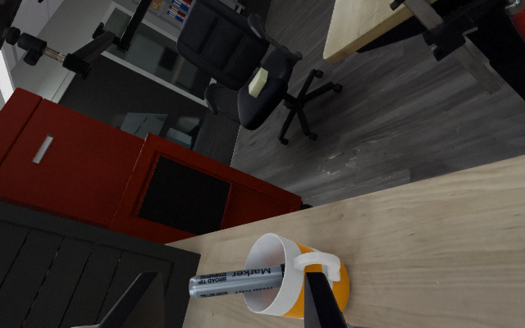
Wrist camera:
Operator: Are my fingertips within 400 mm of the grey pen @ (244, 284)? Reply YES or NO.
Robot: YES.
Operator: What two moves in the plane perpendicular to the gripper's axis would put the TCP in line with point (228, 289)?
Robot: Left by 22 mm and down by 88 mm.
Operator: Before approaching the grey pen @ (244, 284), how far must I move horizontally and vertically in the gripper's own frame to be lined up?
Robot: Left by 6 mm and down by 83 mm.
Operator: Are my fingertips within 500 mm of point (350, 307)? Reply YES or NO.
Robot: YES.
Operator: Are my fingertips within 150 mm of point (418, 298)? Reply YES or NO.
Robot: NO.
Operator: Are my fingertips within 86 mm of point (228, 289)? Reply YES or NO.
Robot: NO.
